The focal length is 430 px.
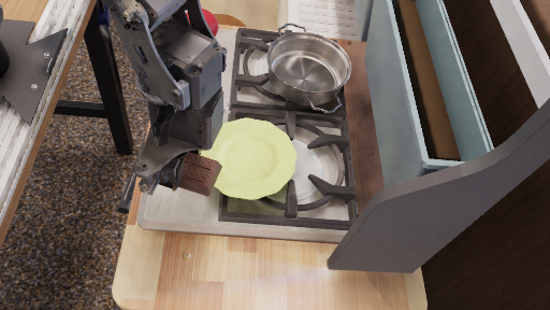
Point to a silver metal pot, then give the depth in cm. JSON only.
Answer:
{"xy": [312, 58], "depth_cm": 53.1}

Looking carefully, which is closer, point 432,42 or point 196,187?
point 196,187

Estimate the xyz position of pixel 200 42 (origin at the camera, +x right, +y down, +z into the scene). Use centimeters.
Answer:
(-4.3, -6.5, 24.8)

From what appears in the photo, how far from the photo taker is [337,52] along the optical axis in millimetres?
507

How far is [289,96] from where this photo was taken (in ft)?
1.558

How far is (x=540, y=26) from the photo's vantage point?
44.5cm

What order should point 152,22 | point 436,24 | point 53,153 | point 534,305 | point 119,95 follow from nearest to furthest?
point 152,22 → point 436,24 → point 534,305 → point 119,95 → point 53,153

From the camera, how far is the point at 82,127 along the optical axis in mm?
1093

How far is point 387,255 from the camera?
1.255 feet

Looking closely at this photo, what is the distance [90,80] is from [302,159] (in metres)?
0.932

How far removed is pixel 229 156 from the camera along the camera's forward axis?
42.8 cm

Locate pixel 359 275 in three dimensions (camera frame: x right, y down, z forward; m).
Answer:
(0.082, 0.116, 0.413)

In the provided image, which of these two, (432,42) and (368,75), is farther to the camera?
(368,75)

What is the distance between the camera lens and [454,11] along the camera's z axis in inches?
25.84

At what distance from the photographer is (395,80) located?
36.7 centimetres

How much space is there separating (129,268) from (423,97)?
30.1 cm

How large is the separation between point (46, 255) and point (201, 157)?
0.713 metres

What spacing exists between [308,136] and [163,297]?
0.752 ft
